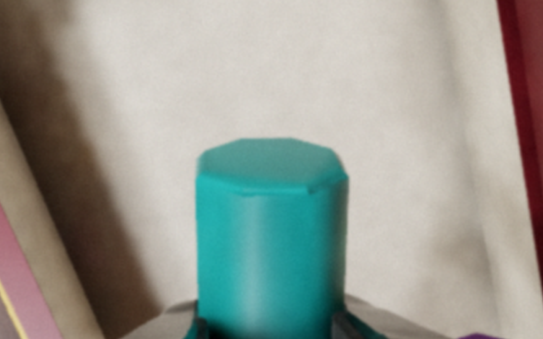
From where this photo was taken, how far away is the spot at pixel (343, 90) in millimetres? Answer: 144 mm.
From where this photo was taken, how far away is the spot at pixel (118, 243) in millimetres? Answer: 149 mm.
From where this photo was taken, how far away is the spot at pixel (411, 215) in millimetres? Answer: 158 mm.
From where this photo was taken, how far away is the spot at pixel (323, 142) in millimetres? Answer: 148 mm.
From where this photo was taken, how far away is the spot at pixel (405, 256) in millimetres? Answer: 161 mm.
From where this photo was taken, how far away is the spot at pixel (206, 176) in millimetres? Answer: 76 mm.
